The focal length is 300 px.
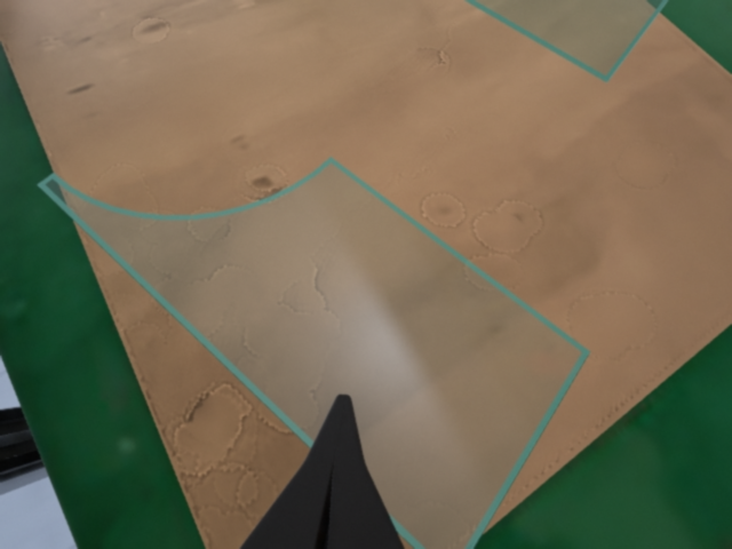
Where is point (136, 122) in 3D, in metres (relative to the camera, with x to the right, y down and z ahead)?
(-0.115, -0.076, 0.149)

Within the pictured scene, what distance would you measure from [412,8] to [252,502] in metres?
0.259

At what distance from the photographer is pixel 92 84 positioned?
15.4 centimetres

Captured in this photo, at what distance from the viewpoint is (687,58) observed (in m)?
0.172

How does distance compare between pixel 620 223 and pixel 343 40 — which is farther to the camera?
pixel 343 40

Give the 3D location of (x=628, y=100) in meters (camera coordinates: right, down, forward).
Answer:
(0.144, -0.095, 0.162)

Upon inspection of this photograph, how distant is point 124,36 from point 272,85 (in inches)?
3.53

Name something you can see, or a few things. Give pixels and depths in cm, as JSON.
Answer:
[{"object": "clear glass offcut", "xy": [456, 407], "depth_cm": 11.5}]

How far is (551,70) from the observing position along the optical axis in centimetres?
16.6

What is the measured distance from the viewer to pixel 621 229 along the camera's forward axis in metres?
0.141

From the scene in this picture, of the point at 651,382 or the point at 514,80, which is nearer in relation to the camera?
the point at 651,382

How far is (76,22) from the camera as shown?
16.5 centimetres

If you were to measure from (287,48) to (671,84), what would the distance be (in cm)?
21.6

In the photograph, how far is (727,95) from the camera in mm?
165

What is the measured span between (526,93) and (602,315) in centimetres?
12.2

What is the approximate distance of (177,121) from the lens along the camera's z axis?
0.150m

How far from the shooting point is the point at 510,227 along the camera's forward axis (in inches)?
5.49

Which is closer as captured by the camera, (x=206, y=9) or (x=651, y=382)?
(x=651, y=382)
